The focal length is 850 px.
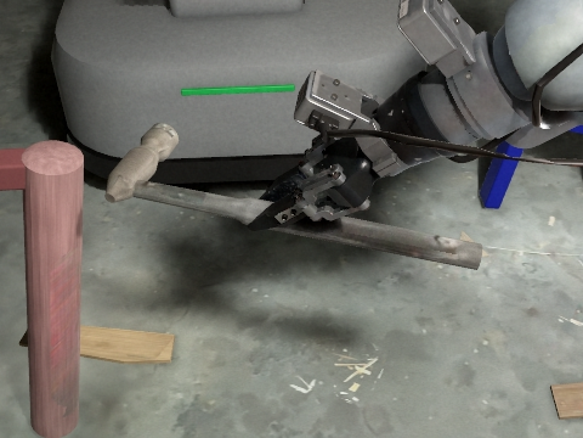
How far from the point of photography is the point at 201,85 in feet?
3.904

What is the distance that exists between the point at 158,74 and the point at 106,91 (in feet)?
0.267

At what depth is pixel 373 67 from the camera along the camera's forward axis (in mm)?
1197

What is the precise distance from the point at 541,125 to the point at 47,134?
1.081m

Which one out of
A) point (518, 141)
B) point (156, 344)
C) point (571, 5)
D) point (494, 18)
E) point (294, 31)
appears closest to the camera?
point (571, 5)

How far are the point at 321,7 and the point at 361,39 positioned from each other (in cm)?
9.2

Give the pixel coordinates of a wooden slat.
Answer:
(579, 405)

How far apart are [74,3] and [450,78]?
856 mm

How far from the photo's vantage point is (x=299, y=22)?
48.20 inches

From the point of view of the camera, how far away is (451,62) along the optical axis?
601mm

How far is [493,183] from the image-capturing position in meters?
1.290

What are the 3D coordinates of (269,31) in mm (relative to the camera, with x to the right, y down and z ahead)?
(-32, -268, 1212)

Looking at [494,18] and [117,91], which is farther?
[494,18]

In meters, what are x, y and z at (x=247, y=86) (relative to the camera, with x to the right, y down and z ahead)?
(-0.062, -0.185, 1.190)

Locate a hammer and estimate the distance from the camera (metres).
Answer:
(139, 162), 0.747 metres

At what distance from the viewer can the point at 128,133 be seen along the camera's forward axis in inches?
48.74

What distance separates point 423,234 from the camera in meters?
0.739

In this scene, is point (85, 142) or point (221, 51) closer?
point (221, 51)

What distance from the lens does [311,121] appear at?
0.633 metres
